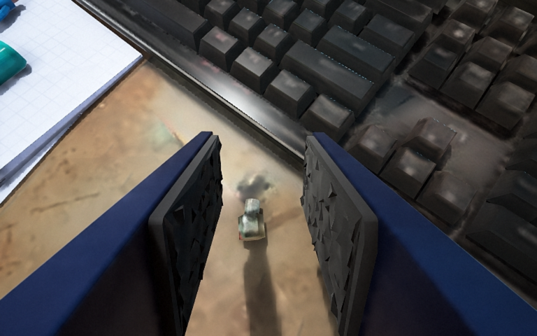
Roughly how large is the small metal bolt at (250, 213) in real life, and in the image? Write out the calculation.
True span: about 1.9 cm
Endpoints: (249, 198), (252, 239)
Span in the image = sqrt((252 - 249)^2 + (239 - 198)^2) = 41 px
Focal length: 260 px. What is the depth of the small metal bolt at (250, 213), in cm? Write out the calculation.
Distance from the camera = focal length * true span / span in the image = 260 * 1.9 / 41 = 12.0 cm
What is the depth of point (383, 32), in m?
0.140
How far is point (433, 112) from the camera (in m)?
0.139
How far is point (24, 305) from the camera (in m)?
0.022
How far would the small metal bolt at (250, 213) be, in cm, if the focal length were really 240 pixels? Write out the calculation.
Distance from the camera = focal length * true span / span in the image = 240 * 1.9 / 41 = 11.1 cm
